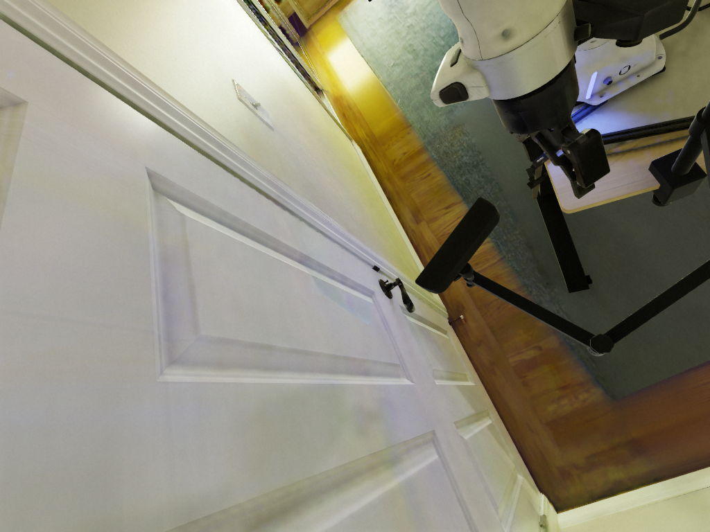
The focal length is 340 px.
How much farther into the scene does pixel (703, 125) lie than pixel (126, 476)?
It's 36 cm deeper.
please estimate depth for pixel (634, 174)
Maybe 78 cm.
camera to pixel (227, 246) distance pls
Close to 44 cm.
